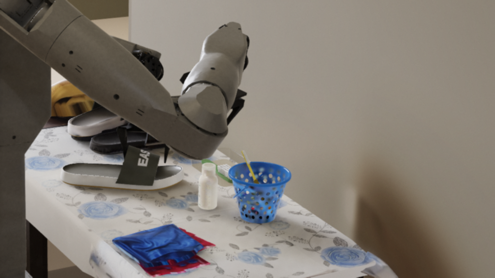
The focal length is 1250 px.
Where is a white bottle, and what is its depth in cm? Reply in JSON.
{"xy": [208, 190], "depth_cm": 281.6}
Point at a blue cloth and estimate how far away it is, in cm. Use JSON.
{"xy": [173, 248], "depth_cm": 259.3}
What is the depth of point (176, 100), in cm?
232.5
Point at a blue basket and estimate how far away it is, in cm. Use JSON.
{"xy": [270, 190], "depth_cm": 273.1}
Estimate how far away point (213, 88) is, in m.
2.380
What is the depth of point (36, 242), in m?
3.306
